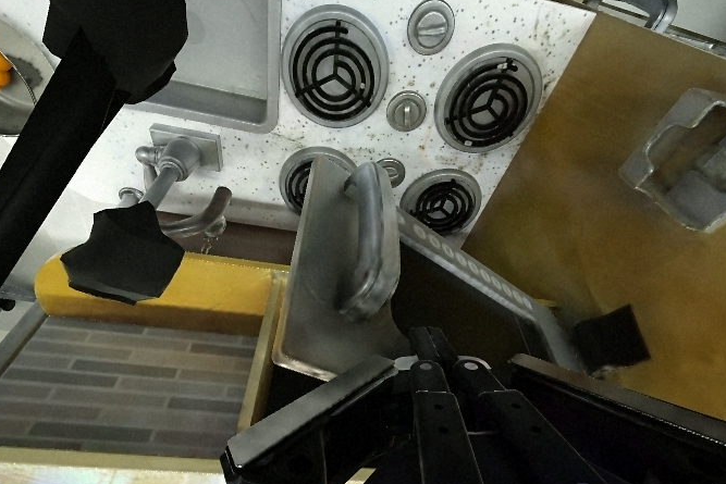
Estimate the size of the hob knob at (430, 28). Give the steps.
Physical size ≈ 3.5 cm
Edges: (415, 28), (447, 28)
Size in the image = 447 − 415 = 32 px
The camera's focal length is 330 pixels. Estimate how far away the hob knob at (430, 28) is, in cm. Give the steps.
Depth = focal length × physical size ÷ size in the image = 330 × 3.5 ÷ 32 = 36.1 cm
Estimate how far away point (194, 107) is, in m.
0.455
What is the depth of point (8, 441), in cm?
30.2
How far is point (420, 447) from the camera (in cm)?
7.7
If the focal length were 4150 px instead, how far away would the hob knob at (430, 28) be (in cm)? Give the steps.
Depth = focal length × physical size ÷ size in the image = 4150 × 3.5 ÷ 32 = 453.9 cm
